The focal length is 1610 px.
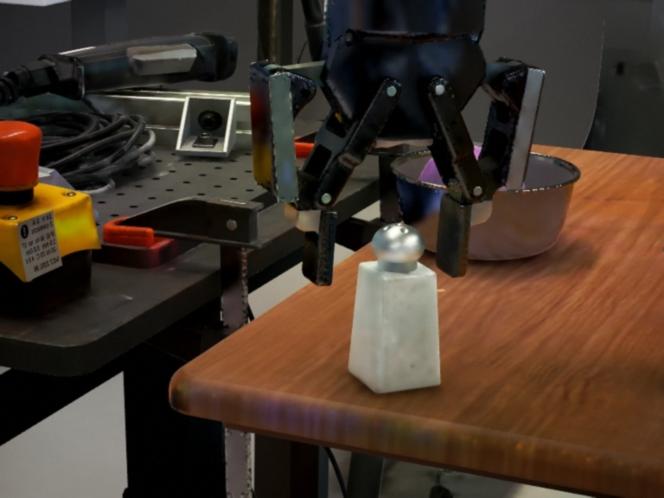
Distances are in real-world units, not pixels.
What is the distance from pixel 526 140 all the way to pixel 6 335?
1.019ft

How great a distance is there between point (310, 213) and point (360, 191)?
1.514 feet

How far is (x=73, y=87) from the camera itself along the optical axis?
121.5cm

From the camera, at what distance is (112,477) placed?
2492mm

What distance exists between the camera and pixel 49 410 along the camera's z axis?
3.320 feet

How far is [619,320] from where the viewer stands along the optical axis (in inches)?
34.98

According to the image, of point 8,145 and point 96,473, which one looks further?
point 96,473

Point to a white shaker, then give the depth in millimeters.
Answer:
[385,332], 767 millimeters

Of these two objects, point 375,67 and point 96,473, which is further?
point 96,473

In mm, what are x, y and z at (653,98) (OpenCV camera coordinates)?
(439, -205, 2199)

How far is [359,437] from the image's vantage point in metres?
0.756

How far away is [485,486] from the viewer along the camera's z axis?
2.489 m

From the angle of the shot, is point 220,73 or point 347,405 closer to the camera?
point 347,405

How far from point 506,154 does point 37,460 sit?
190.0cm

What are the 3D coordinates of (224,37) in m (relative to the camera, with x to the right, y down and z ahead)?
(-0.089, -0.174, 1.325)

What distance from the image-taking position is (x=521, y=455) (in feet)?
2.379

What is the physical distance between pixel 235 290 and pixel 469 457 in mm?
300

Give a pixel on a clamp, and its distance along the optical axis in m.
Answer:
(200,216), 0.996 m

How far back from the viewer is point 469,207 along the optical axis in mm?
771

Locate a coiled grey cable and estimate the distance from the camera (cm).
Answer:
(140,162), 118.1 cm
